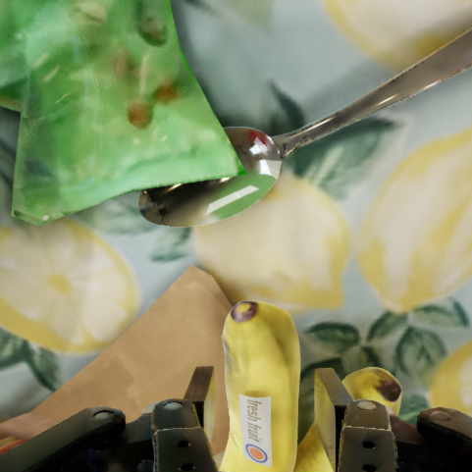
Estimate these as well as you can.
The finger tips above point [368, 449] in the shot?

Yes

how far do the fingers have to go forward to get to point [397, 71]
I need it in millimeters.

11 millimeters

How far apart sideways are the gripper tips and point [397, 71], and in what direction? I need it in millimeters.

53 millimeters right

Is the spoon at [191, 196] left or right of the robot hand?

Left

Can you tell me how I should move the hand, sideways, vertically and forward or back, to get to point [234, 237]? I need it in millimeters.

13 millimeters left, 58 millimeters up, 37 millimeters forward

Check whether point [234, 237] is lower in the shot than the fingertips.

No

